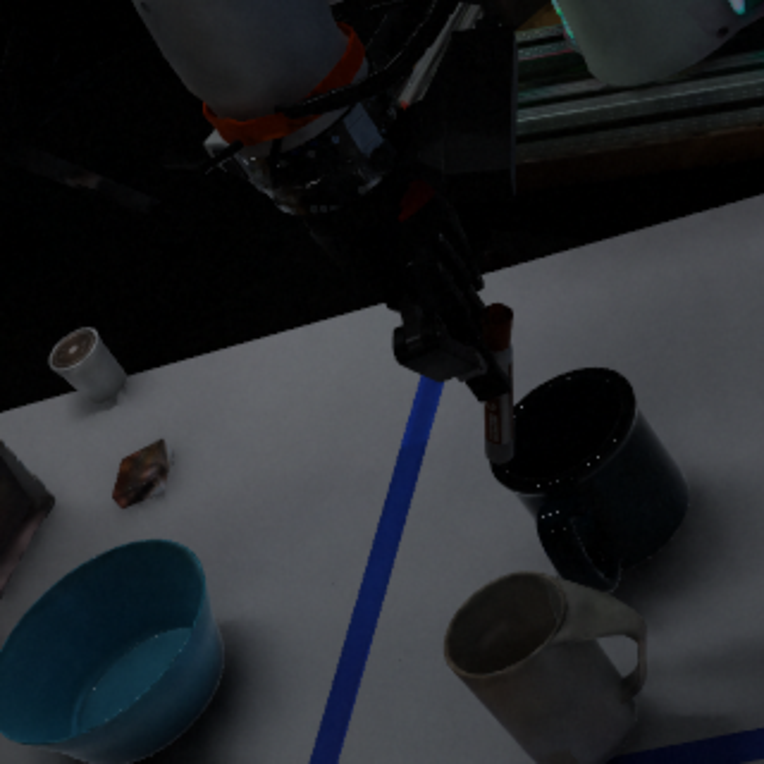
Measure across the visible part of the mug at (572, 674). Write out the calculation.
Actual size ≈ 12.5 cm
Edges: (483, 585), (631, 732)
Size in pixels = √((631 − 483)² + (732 − 585)²) = 209 px
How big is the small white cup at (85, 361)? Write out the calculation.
Actual size ≈ 6.3 cm
Edges: (63, 339), (117, 393)
Size in pixels = √((117 − 63)² + (393 − 339)²) = 76 px
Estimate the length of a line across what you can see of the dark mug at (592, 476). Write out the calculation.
Actual size ≈ 13.3 cm
Edges: (535, 387), (645, 558)
Size in pixels = √((645 − 535)² + (558 − 387)²) = 203 px
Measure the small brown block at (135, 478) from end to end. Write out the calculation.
Actual size ≈ 4.8 cm
Edges: (112, 490), (169, 462)
Size in pixels = √((169 − 112)² + (490 − 462)²) = 64 px
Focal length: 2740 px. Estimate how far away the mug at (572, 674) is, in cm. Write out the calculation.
Depth = focal length × actual size ÷ size in pixels = 2740 × 12.5 ÷ 209 = 163.9 cm
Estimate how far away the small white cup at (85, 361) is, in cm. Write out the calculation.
Depth = focal length × actual size ÷ size in pixels = 2740 × 6.3 ÷ 76 = 227.1 cm
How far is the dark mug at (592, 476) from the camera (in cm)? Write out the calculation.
Depth = focal length × actual size ÷ size in pixels = 2740 × 13.3 ÷ 203 = 179.5 cm
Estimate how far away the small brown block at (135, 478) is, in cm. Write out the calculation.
Depth = focal length × actual size ÷ size in pixels = 2740 × 4.8 ÷ 64 = 205.5 cm
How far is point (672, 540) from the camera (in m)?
1.758
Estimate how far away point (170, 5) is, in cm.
138.5
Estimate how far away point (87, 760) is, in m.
1.854
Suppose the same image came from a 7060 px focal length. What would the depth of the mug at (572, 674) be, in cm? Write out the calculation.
Depth = focal length × actual size ÷ size in pixels = 7060 × 12.5 ÷ 209 = 422.2 cm
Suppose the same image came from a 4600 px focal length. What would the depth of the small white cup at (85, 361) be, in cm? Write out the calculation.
Depth = focal length × actual size ÷ size in pixels = 4600 × 6.3 ÷ 76 = 381.3 cm
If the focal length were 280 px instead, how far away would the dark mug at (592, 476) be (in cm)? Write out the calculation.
Depth = focal length × actual size ÷ size in pixels = 280 × 13.3 ÷ 203 = 18.3 cm
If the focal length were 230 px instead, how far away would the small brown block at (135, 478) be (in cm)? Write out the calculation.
Depth = focal length × actual size ÷ size in pixels = 230 × 4.8 ÷ 64 = 17.2 cm
